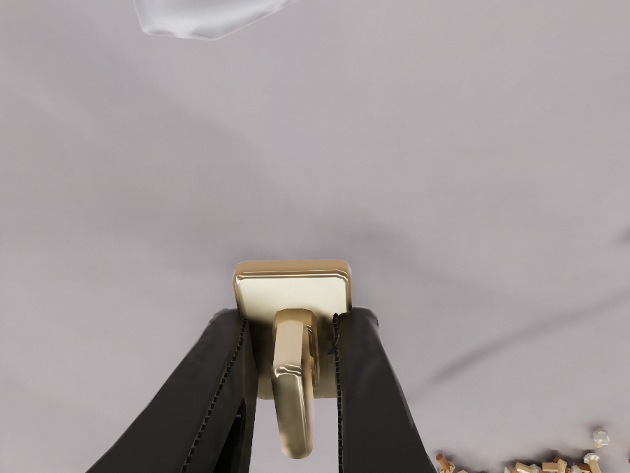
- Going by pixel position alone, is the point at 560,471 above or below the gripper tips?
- below
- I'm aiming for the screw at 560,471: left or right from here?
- right
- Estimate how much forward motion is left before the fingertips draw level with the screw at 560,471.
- 1.5 cm
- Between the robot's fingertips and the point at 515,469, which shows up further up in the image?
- the robot's fingertips
